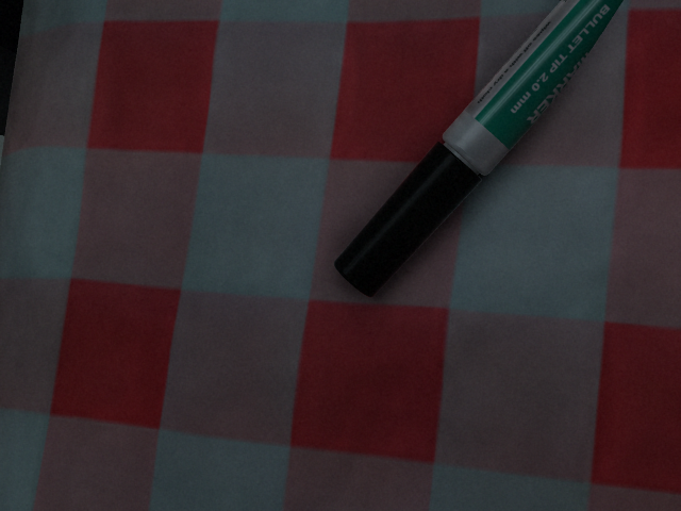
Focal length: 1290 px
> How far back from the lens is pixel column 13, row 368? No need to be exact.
The picture puts pixel column 13, row 368 at a depth of 39 cm.
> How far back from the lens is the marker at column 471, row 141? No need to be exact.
The picture puts the marker at column 471, row 141 at a depth of 34 cm.
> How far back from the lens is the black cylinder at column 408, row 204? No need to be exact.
The picture puts the black cylinder at column 408, row 204 at a depth of 34 cm.
